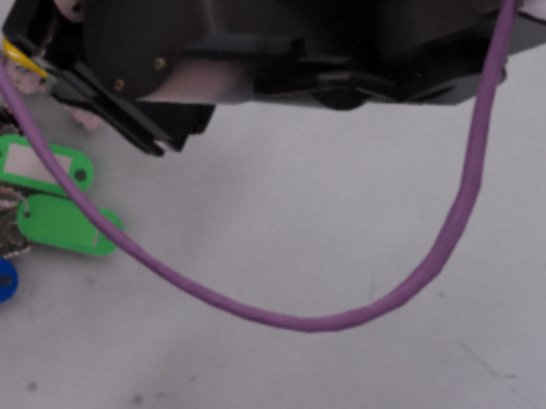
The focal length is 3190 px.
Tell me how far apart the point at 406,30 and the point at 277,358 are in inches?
11.01

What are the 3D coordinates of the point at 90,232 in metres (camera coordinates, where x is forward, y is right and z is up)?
(1.431, -0.082, -0.012)

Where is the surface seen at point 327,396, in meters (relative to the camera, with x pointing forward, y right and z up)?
(1.426, 0.024, -0.086)

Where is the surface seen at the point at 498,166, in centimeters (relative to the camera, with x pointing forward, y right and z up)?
(145.7, 10.3, 1.7)

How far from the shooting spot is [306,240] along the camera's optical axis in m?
1.442

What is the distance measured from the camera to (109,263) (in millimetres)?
1433

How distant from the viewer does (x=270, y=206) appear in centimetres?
144.5

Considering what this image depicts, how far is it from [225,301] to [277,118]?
33.2 centimetres

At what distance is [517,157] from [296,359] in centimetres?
13.9

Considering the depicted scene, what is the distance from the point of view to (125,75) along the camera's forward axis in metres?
1.200

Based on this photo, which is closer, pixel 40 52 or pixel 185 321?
pixel 40 52

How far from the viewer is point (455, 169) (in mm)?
1455

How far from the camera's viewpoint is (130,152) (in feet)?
4.744

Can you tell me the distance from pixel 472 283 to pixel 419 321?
0.100 ft

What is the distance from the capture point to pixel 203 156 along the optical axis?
1.448 metres

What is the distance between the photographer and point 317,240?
4.733 feet

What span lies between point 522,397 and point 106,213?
0.204m

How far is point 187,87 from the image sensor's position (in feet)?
3.924

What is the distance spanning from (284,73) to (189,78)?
0.045 metres
